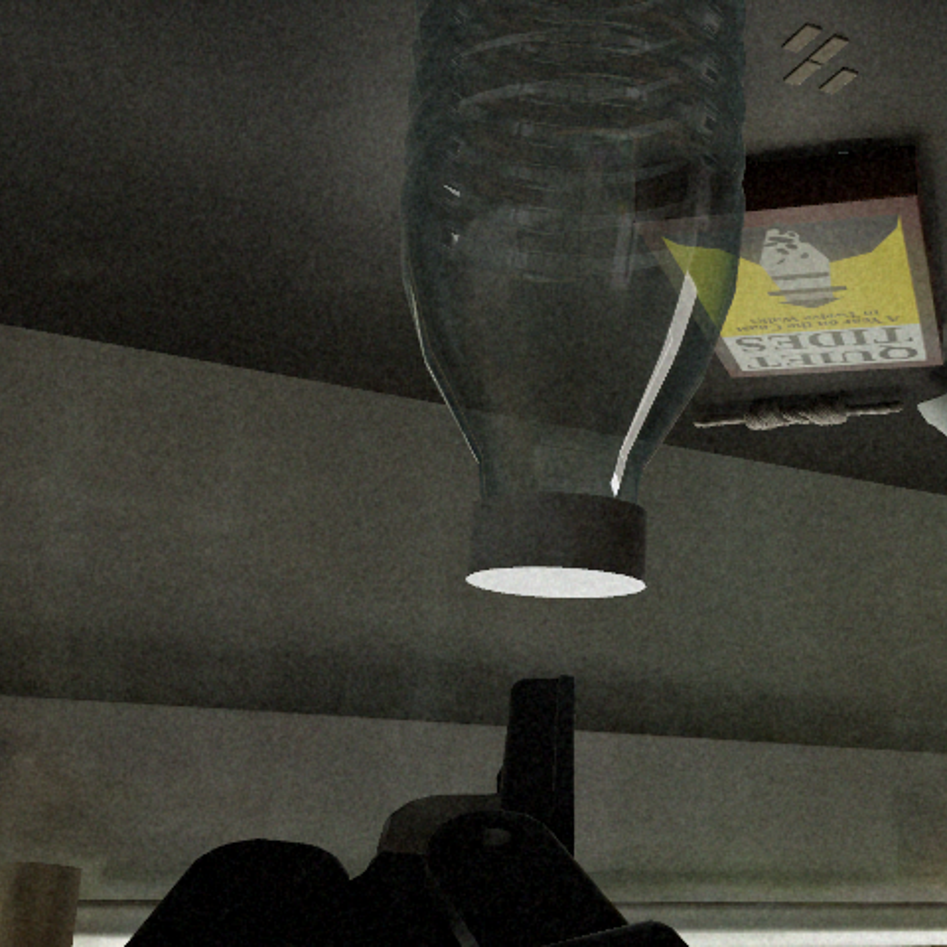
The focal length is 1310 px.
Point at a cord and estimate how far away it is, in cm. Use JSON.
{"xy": [772, 417], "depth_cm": 76.3}
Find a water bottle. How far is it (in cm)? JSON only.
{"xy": [553, 145], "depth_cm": 20.2}
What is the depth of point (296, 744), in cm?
103.4
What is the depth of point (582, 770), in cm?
113.5
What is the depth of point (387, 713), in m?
1.15
